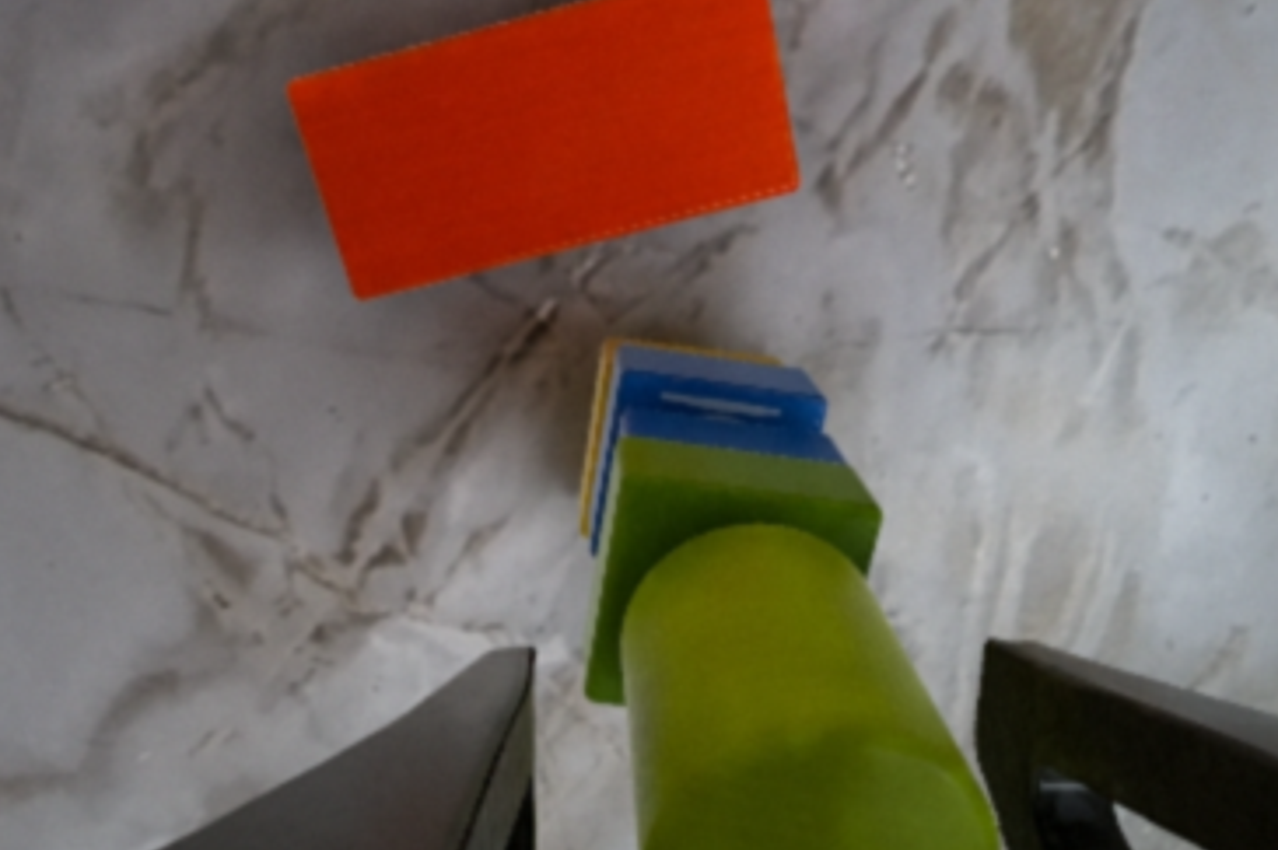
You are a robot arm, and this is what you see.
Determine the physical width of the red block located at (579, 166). 2.7 centimetres
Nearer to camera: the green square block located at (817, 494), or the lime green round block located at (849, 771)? The lime green round block
